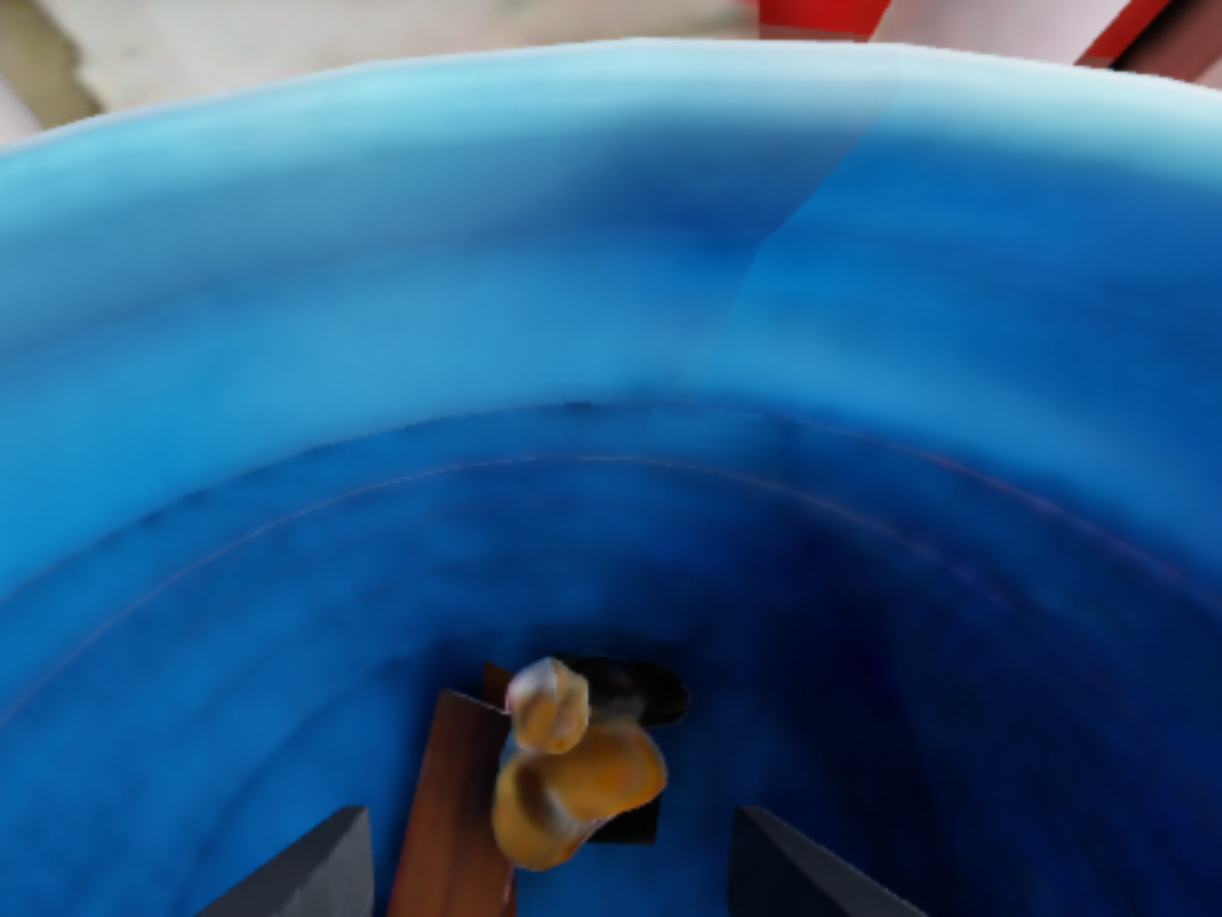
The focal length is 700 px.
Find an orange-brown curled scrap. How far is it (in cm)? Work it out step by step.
Pixel: (601, 755)
Opposite edges: (494, 800), (620, 711)
Span in the image = √((620 - 494)² + (800 - 711)²) = 154 px
Actual span ≈ 2.8 cm
Depth = focal length · actual span / span in the image = 700 · 2.8 / 154 = 12.7 cm
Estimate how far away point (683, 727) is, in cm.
15.3
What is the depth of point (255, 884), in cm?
6.1
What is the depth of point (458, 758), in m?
0.140
